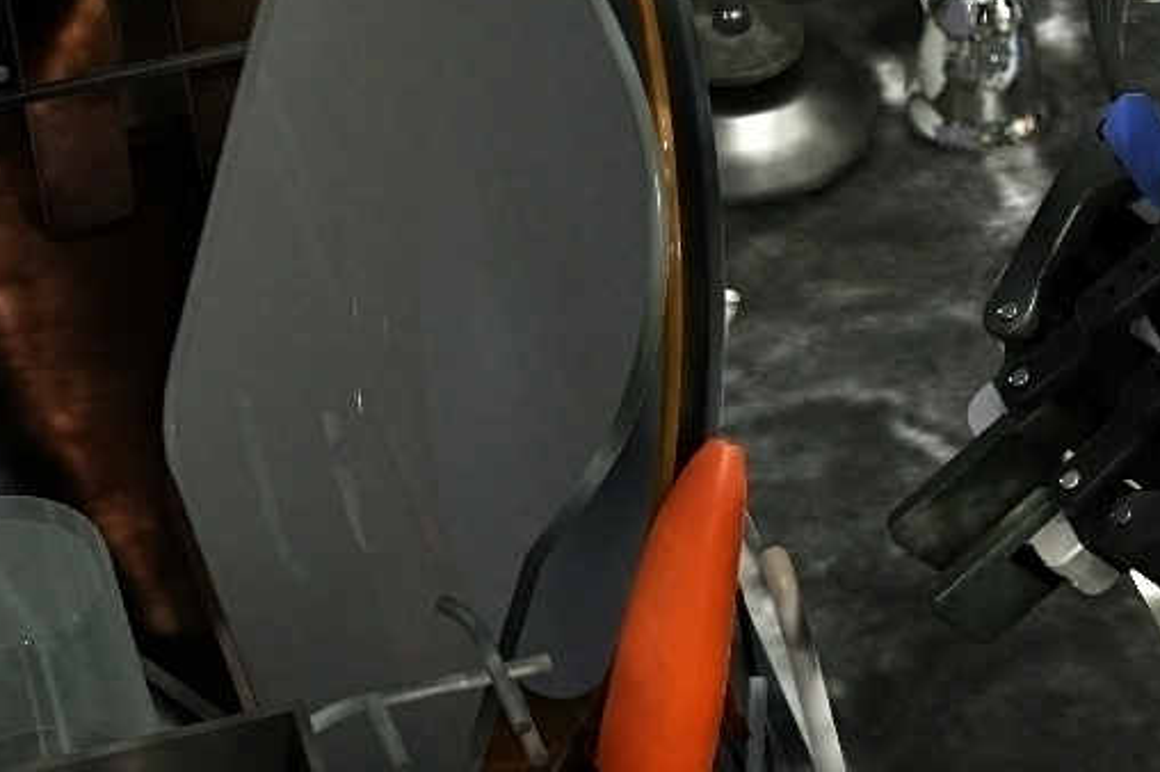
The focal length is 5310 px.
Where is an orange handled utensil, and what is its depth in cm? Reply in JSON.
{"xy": [681, 725], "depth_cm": 115.9}
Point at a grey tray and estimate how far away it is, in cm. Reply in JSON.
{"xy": [462, 97], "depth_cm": 123.9}
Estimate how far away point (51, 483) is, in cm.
143.8
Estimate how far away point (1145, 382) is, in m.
1.14
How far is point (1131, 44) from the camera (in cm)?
156.7
